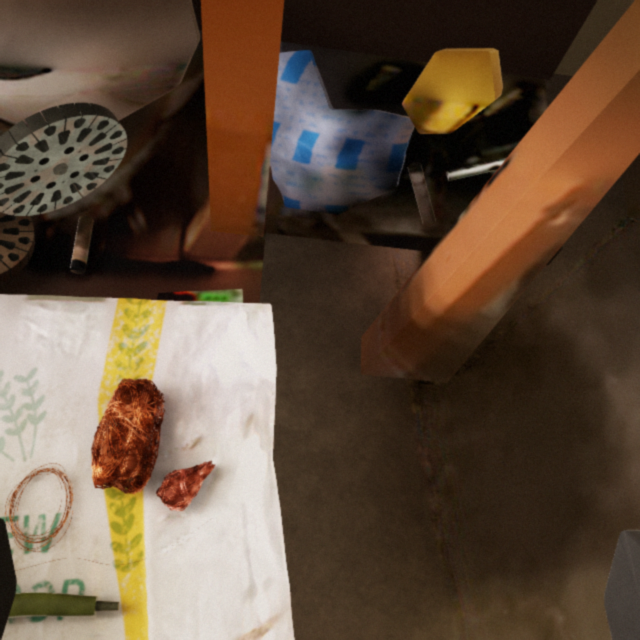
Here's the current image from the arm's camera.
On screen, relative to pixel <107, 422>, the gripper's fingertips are lower.
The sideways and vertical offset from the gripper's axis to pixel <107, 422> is 15cm to the left and 21cm down.
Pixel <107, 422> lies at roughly 53cm from the camera.
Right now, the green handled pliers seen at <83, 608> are 43cm from the gripper tips.
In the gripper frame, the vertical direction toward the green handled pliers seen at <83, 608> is down.
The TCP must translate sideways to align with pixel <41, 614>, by 18cm to the left.
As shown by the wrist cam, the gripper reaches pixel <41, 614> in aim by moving down.
